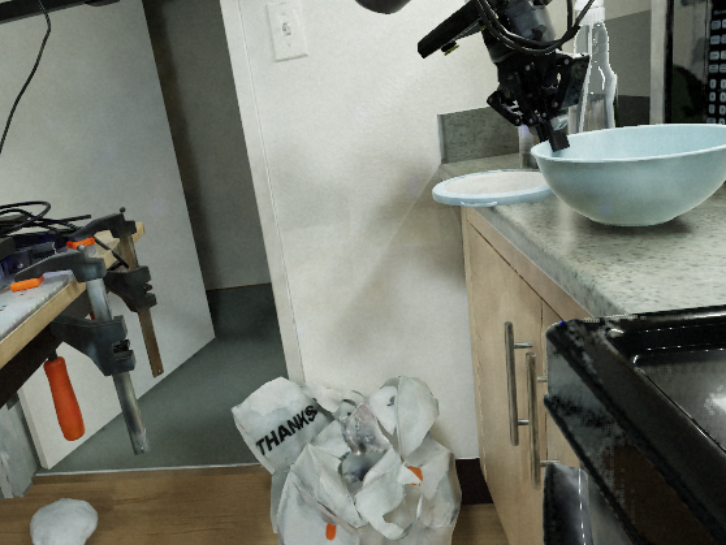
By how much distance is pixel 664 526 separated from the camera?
0.209 m

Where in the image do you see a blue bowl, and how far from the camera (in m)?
(583, 176), 0.554 m

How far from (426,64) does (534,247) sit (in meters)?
0.599

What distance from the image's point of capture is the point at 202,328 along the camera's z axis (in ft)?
7.591

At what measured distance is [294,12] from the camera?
3.316 feet

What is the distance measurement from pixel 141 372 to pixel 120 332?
62.59 inches

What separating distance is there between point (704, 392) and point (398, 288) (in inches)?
38.64

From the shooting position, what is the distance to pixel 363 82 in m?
1.074

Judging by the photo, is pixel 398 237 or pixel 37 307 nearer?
pixel 37 307

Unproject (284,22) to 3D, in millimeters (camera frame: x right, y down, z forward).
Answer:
(-165, -508, 1016)

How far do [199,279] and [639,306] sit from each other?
2066 mm

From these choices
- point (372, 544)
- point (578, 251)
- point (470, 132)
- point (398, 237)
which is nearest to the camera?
point (578, 251)

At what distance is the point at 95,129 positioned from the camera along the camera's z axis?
1.703 meters

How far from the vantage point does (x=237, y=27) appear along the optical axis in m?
1.007

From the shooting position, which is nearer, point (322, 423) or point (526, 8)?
point (526, 8)

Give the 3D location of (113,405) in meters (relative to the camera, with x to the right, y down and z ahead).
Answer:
(-0.931, 0.489, 1.847)

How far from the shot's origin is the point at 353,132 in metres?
1.108

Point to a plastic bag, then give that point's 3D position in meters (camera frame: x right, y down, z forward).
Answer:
[389,532], at (0.031, 0.440, 0.965)

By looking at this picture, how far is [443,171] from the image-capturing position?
3.606ft
